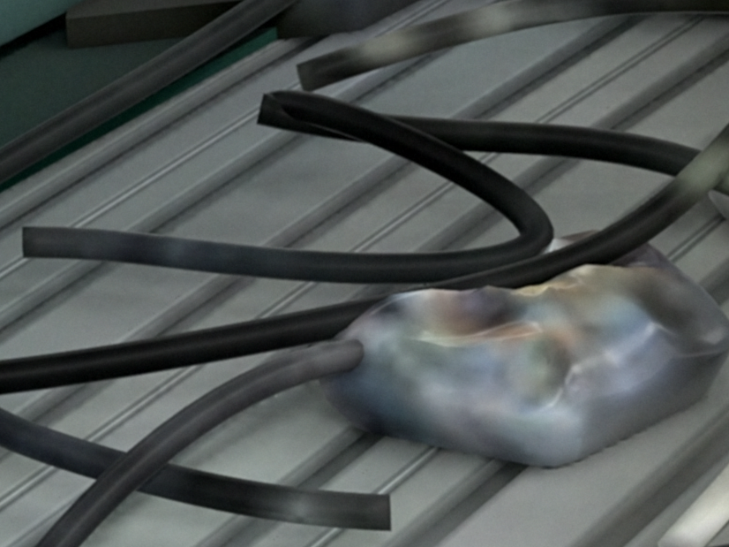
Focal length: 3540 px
Taking depth into account, the point at (x=490, y=459) and the point at (x=717, y=71) are 16.2cm apart.
The camera's distance to the point at (x=722, y=392) comes out to 60.1cm.
A straight line from the point at (x=444, y=383) to the point at (x=53, y=533) would be 7.6cm long.
Of the point at (x=489, y=430) and the point at (x=717, y=71), the one in front from the camera's view is the point at (x=489, y=430).
